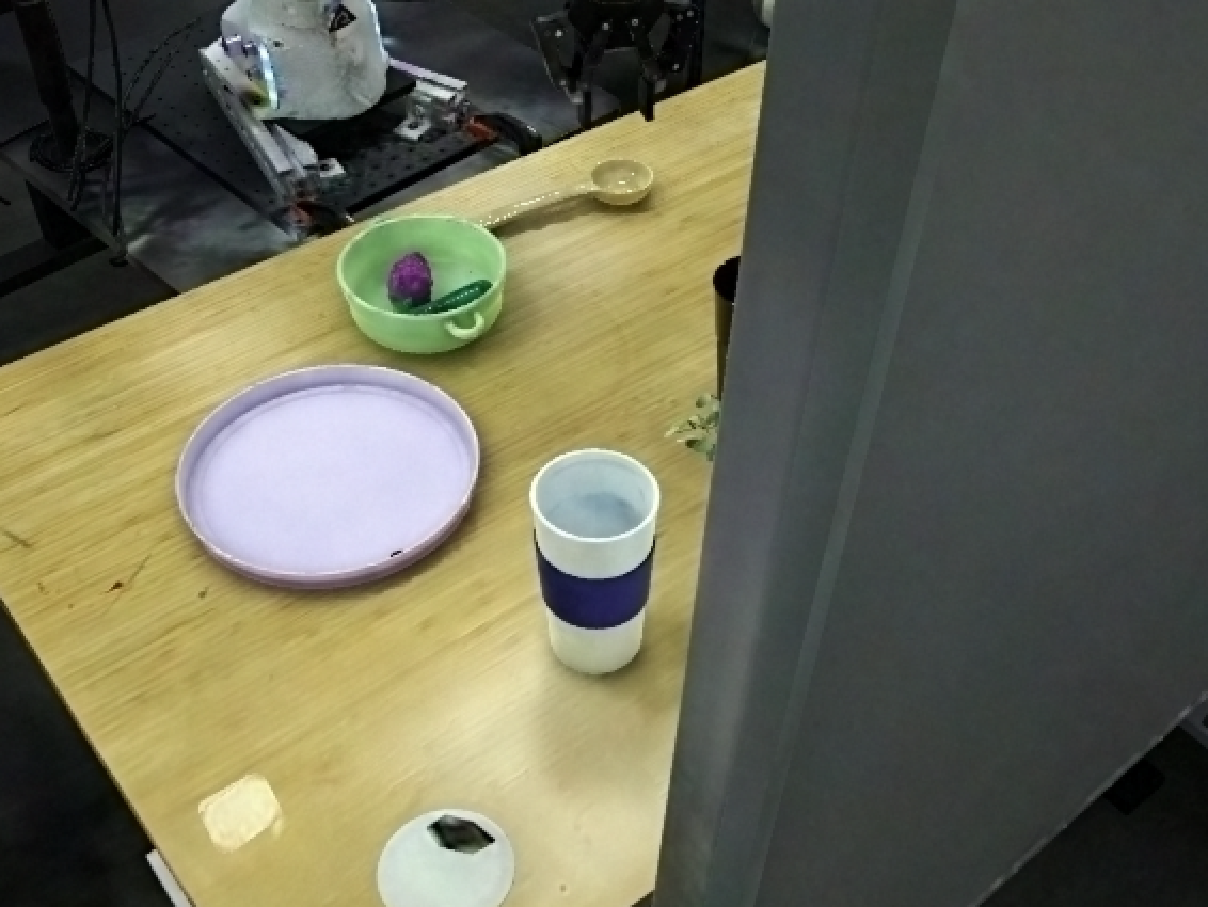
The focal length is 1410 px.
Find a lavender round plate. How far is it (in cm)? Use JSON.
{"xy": [387, 462], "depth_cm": 120.0}
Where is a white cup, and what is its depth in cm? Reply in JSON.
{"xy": [570, 513], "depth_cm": 102.8}
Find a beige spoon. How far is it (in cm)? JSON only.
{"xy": [628, 186], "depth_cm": 148.8}
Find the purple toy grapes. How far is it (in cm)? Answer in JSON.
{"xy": [406, 278], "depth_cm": 130.4}
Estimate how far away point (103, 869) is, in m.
1.83
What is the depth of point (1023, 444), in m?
0.66
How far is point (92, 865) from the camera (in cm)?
183.5
